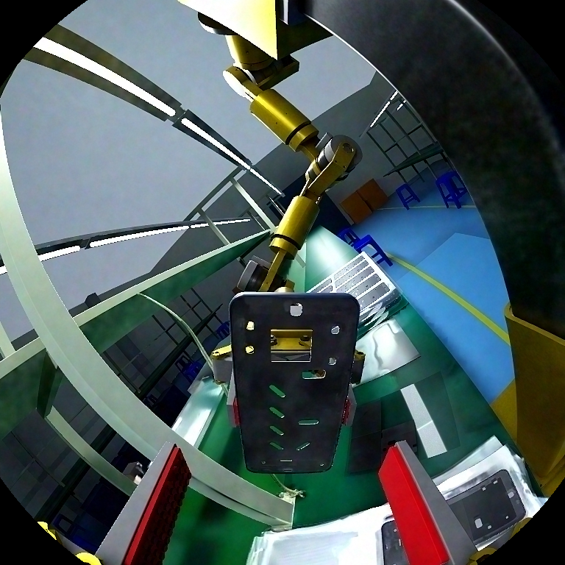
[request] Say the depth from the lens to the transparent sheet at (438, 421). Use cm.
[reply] 25.7 cm.
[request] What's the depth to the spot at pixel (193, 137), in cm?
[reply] About 97.4 cm from the camera.
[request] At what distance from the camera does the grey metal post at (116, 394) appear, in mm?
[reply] I'd say 208 mm.
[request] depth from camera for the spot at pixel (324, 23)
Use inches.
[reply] 4.9 in.
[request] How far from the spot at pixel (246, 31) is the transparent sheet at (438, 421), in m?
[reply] Looks like 0.622 m.
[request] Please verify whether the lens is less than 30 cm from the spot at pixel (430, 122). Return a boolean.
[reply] True
